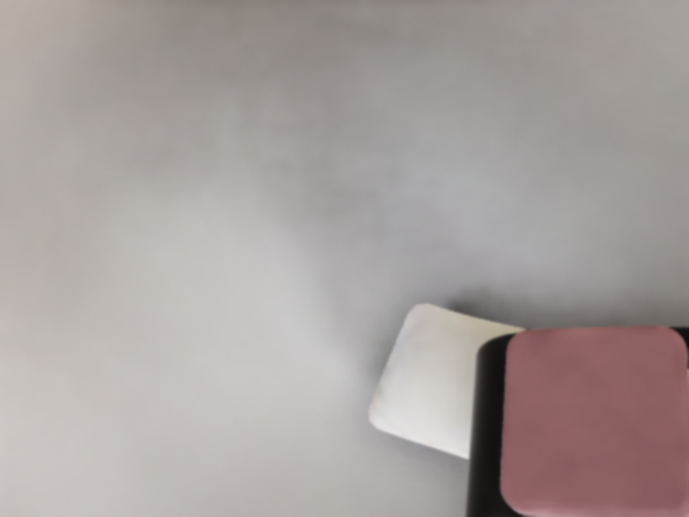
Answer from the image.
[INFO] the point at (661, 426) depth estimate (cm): 8.5
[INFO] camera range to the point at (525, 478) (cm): 8.8
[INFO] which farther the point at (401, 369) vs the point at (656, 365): point at (401, 369)
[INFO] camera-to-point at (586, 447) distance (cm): 8.7
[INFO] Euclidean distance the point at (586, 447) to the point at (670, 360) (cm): 1.4
